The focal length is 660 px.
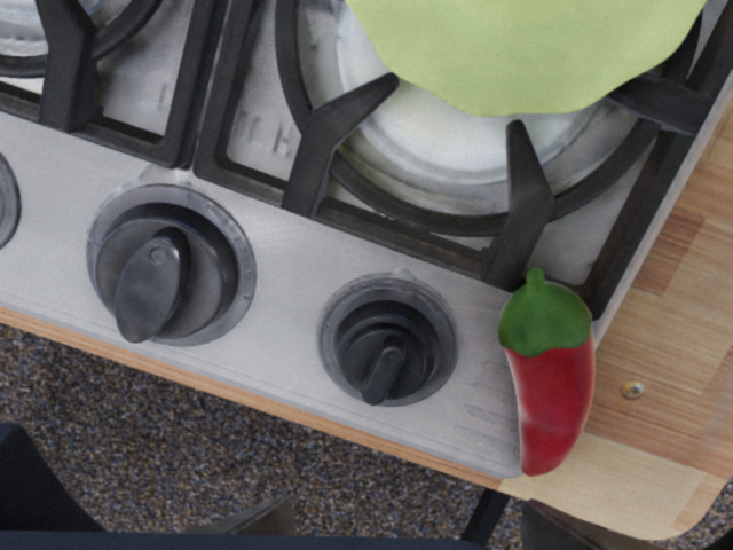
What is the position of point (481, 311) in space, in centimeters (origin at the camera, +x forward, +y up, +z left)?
(22.3, -1.2, -3.9)

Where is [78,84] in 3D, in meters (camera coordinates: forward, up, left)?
(0.191, 0.055, 0.083)

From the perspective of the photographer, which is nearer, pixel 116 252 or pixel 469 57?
pixel 469 57

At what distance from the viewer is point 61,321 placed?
240mm

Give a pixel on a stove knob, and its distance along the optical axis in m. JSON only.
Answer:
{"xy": [155, 262], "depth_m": 0.204}

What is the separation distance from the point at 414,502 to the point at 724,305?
30.02 inches

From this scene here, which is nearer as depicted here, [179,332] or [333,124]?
[333,124]

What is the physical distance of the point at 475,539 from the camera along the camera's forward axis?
73.7cm

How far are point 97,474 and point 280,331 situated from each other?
85.3 cm

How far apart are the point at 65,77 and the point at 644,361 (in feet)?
0.69

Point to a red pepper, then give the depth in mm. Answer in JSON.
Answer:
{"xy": [540, 367], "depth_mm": 190}

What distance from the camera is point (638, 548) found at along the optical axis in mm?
101

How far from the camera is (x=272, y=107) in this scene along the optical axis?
205 millimetres

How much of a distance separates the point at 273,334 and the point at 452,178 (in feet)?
0.27

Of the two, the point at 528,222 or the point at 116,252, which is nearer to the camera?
the point at 528,222

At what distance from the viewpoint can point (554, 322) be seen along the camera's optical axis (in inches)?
7.24

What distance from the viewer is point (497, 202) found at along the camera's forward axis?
0.686 feet

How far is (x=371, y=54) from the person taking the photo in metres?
0.19

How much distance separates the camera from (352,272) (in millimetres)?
222
